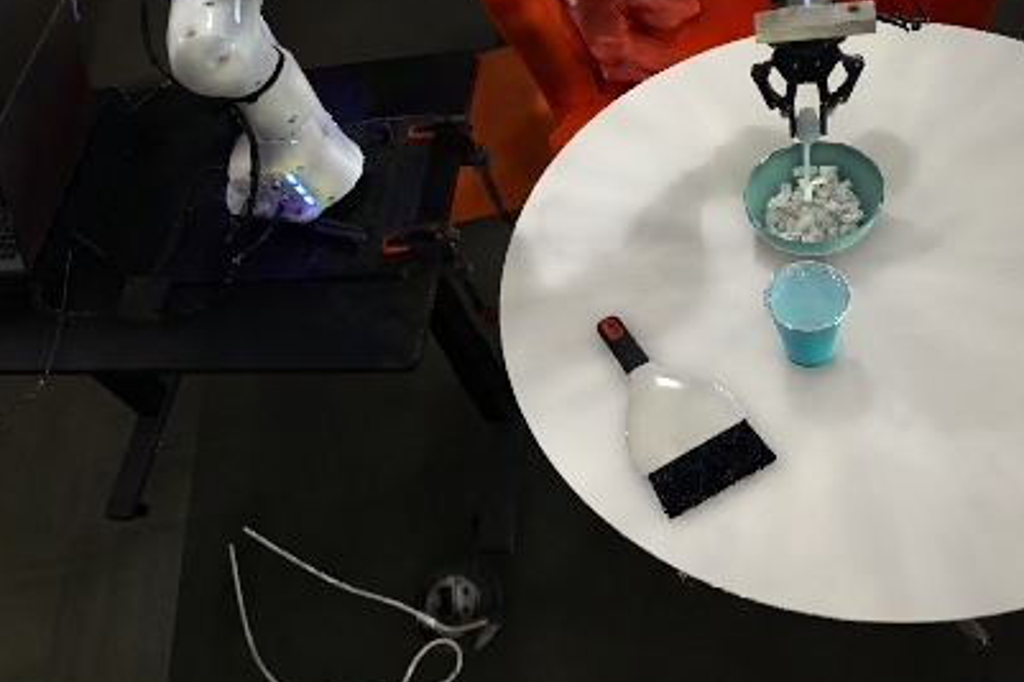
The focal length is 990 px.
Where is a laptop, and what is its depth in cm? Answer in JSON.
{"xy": [60, 123], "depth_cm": 152.2}
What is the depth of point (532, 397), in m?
1.324
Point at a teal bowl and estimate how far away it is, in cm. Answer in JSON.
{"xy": [772, 174], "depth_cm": 136.6}
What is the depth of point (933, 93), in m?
1.403
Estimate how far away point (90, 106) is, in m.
1.652
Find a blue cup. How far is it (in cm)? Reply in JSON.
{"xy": [798, 300], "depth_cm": 122.2}
